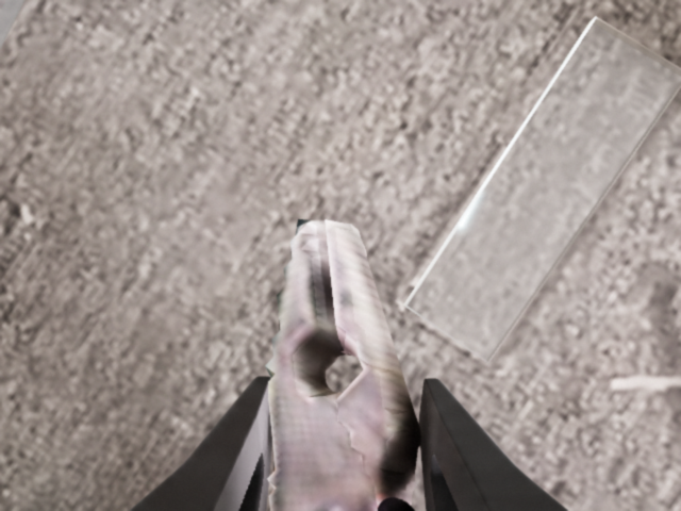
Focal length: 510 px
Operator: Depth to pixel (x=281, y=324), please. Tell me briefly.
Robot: Roughly 4.0 in from the viewpoint.
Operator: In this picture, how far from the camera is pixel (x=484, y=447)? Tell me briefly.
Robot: Its depth is about 3.1 in.
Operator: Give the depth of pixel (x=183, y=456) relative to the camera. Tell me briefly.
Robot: About 5.9 in from the camera.
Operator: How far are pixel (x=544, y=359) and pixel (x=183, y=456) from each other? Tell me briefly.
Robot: The distance is about 4.4 in.
